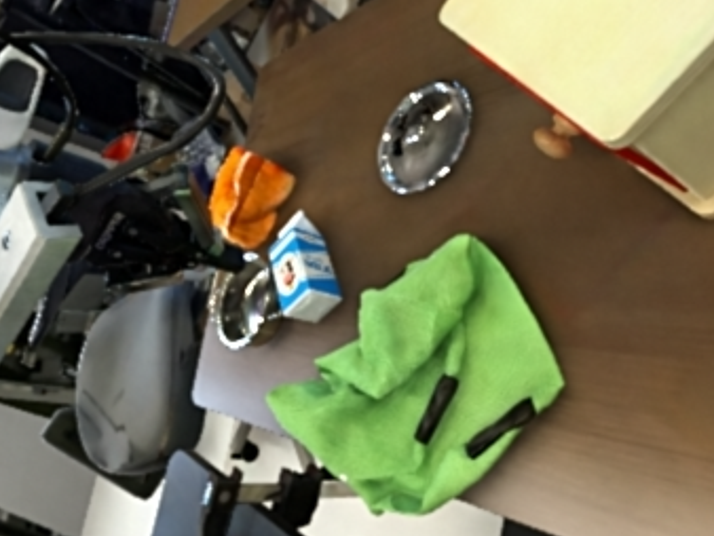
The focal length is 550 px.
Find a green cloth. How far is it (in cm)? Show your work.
Position in the image: (425, 334)
Edge pixels: (333, 475), (517, 287)
Size in pixels = √((517 − 333)² + (475 − 287)²) = 263 px
Real size ≈ 18.8 cm
Depth = focal length × real size / size in pixels = 550 × 18.8 / 263 = 39.3 cm
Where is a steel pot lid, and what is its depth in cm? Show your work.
Position in the image: (427, 117)
Edge pixels: (397, 190), (451, 81)
Size in pixels = √((451 − 397)² + (190 − 81)²) = 122 px
Real size ≈ 9.6 cm
Depth = focal length × real size / size in pixels = 550 × 9.6 / 122 = 43.3 cm
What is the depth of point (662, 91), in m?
0.208
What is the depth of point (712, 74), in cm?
21.7
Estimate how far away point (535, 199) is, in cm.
36.5
